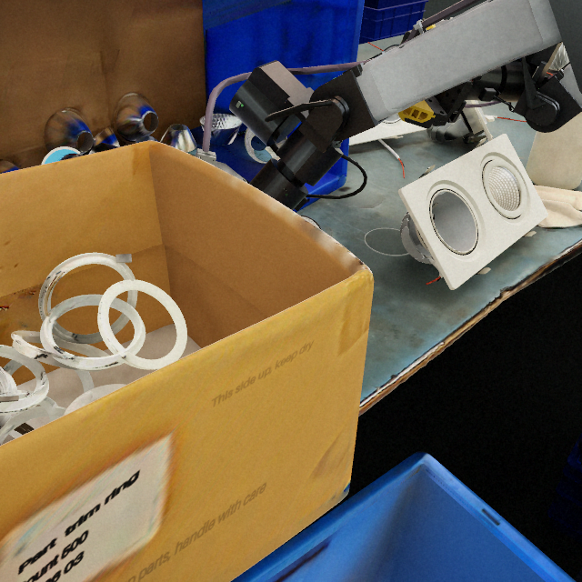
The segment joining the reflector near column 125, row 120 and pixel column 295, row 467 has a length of 71.5 cm.
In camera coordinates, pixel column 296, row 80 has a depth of 67.0 cm.
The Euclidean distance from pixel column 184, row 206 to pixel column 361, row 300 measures 25.0 cm.
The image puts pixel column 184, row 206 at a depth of 60.9 cm.
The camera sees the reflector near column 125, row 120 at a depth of 99.5 cm.
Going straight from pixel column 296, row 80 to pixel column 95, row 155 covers 23.0 cm.
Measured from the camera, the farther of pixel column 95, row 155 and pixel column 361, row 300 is pixel column 95, row 155.
